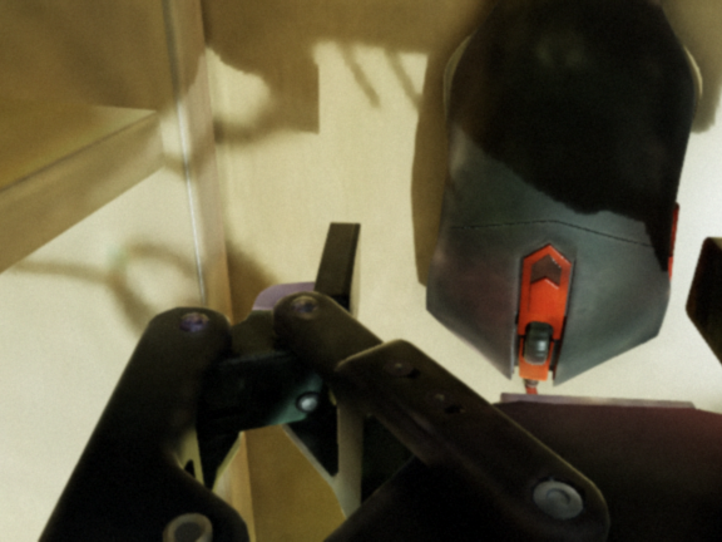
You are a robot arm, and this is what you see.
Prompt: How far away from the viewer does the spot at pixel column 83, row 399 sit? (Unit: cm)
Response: 26.2 cm

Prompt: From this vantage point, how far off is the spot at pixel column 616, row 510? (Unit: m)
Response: 0.079 m

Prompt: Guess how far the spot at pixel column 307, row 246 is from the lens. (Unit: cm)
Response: 22.4 cm

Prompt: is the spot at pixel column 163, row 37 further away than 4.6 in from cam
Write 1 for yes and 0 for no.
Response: 1

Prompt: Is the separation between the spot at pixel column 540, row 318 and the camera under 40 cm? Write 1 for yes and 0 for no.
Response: 1

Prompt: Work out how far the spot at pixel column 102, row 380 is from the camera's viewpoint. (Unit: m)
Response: 0.254 m

